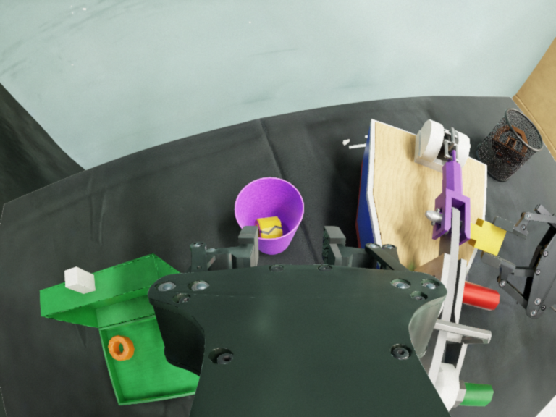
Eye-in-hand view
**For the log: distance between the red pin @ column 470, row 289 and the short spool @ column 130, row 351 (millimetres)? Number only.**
338

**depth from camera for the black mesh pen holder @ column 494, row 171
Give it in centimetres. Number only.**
34

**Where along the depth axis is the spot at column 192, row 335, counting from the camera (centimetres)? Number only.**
6

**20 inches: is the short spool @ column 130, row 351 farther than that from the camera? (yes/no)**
No

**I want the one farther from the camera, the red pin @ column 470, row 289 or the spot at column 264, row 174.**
spot at column 264, row 174

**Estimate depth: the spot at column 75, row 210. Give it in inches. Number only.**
13

